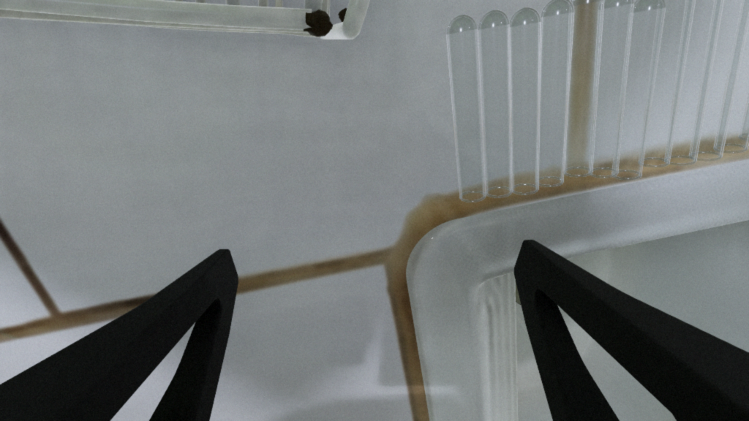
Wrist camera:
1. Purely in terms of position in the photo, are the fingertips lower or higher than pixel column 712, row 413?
higher
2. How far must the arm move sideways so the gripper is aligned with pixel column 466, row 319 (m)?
right 0.049 meters
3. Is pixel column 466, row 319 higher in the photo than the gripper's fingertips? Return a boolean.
false
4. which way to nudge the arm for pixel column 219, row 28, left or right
left
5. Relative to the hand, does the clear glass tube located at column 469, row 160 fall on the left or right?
right
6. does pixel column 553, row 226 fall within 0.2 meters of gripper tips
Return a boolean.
true
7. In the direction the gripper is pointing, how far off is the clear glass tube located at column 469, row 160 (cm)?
4.9 centimeters
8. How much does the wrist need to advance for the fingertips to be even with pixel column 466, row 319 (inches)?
1.4 inches
